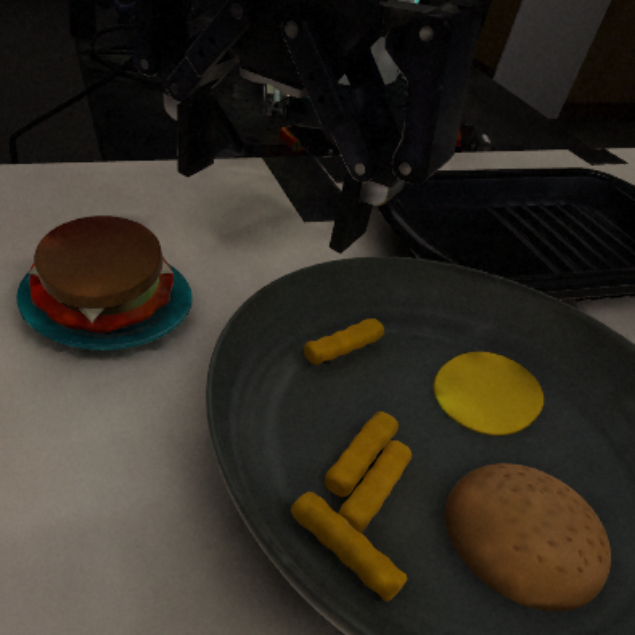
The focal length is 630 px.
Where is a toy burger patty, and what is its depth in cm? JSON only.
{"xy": [110, 275], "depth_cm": 33.0}
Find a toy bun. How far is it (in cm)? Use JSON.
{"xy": [545, 536], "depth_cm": 25.2}
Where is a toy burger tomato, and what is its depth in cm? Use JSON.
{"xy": [166, 283], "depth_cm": 36.3}
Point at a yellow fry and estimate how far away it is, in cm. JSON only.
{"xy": [386, 468], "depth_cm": 28.1}
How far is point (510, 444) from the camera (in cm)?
31.8
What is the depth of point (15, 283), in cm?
37.8
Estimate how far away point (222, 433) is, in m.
0.27
